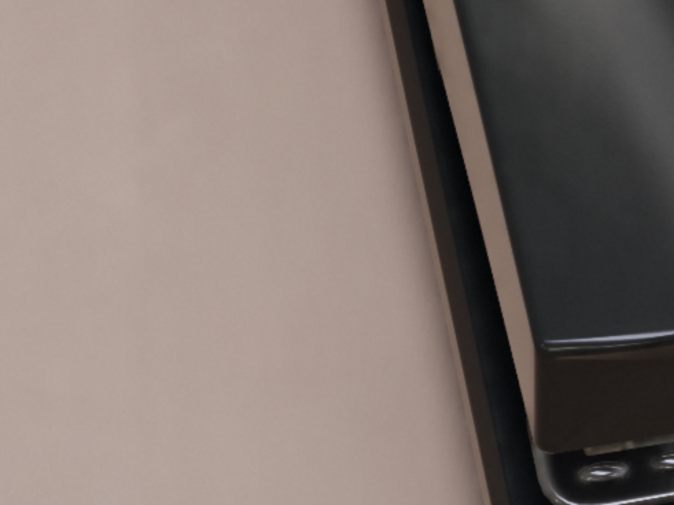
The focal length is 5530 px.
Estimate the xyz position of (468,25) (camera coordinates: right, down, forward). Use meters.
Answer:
(0.014, -0.024, 0.579)

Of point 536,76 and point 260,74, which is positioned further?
point 260,74

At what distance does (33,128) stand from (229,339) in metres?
0.035

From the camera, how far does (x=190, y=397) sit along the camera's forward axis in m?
0.615

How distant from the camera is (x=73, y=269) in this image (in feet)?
2.040

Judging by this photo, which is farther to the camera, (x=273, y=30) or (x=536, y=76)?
(x=273, y=30)

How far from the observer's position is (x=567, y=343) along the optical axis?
558 mm

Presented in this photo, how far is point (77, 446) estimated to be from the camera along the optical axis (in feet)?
2.009

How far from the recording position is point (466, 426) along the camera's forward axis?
0.614 meters

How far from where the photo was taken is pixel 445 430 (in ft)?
2.013

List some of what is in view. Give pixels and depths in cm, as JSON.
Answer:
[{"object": "black stapler", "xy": [588, 136], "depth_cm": 57.0}]

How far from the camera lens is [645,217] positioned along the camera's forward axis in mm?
564

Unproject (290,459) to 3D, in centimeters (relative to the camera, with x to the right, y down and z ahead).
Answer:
(-0.5, 2.3, 61.2)

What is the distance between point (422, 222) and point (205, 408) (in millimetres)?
33

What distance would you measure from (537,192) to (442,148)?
5.1cm

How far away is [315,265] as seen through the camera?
0.622 m

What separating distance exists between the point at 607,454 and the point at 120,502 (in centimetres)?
5.4

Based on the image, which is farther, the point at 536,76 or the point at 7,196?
the point at 7,196
